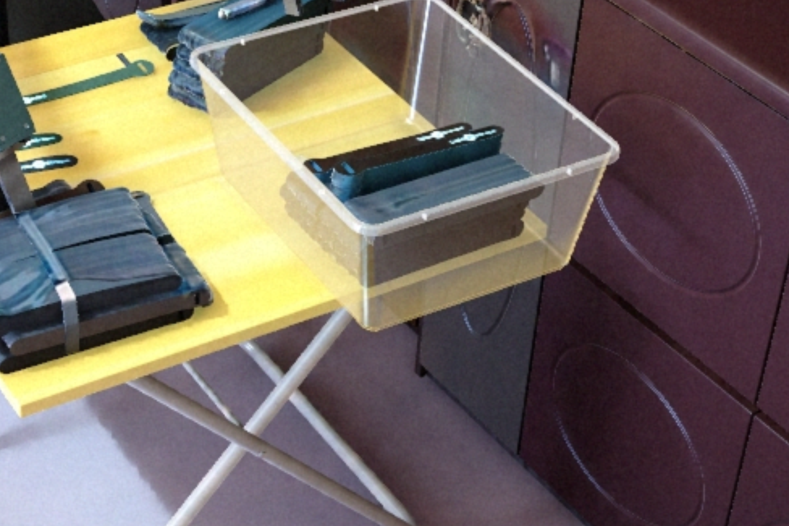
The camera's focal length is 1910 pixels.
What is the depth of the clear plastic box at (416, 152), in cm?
193.8
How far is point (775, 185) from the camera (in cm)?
185.4
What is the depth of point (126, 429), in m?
2.476
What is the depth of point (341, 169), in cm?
188.0
